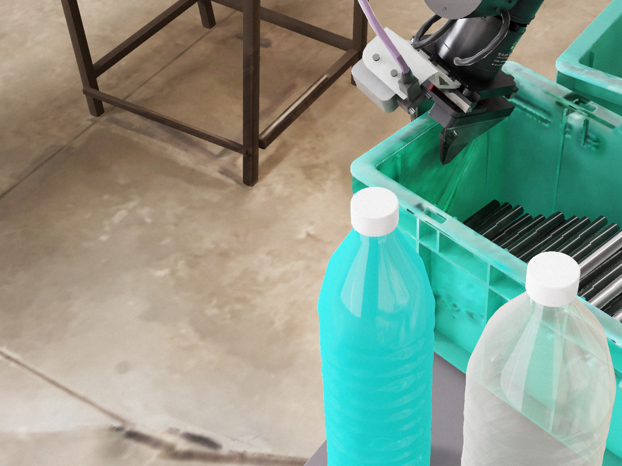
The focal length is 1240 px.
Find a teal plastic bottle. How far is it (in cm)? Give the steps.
Position in the image: (367, 418)
Endpoints: (320, 346), (433, 346)
Apparent size = 433 − 320 = 113 px
True size ≈ 7.8 cm
Depth = focal length × true size / apparent size = 1240 × 7.8 / 113 = 85.6 cm
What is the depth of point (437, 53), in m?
1.00
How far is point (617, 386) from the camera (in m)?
0.93
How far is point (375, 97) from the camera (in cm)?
94.7
